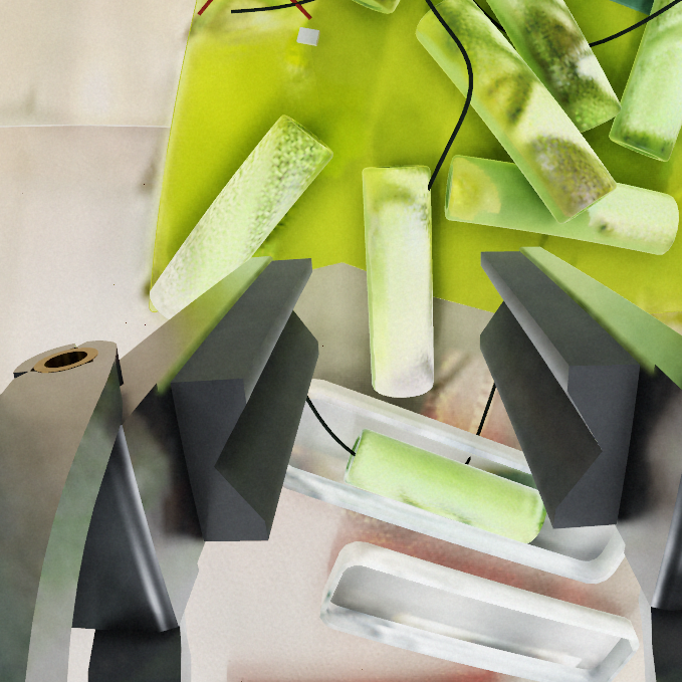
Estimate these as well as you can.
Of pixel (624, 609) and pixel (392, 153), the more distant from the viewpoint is pixel (624, 609).
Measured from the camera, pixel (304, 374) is 105 mm away.
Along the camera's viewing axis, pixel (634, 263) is 145 mm out.
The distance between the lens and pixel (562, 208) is 117 mm.
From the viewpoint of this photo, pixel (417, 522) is 160 mm away.
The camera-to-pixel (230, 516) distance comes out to 66 mm.
